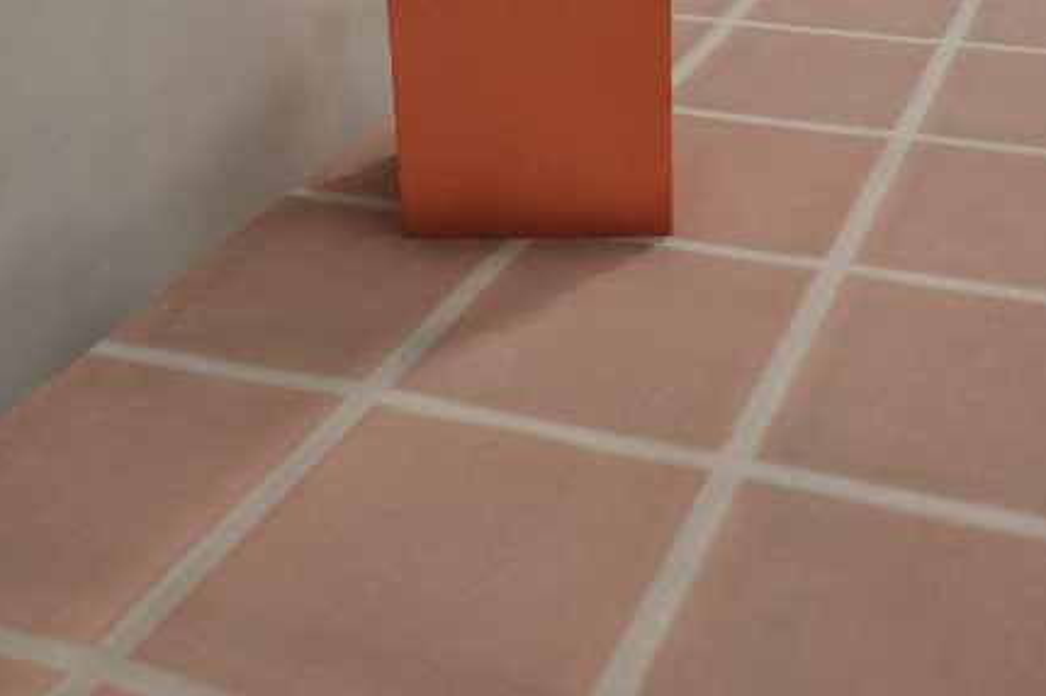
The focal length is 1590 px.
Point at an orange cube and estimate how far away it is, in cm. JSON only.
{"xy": [587, 91], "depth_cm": 19.6}
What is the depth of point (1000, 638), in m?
0.127
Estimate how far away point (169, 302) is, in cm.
19.0
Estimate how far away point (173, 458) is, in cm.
15.6
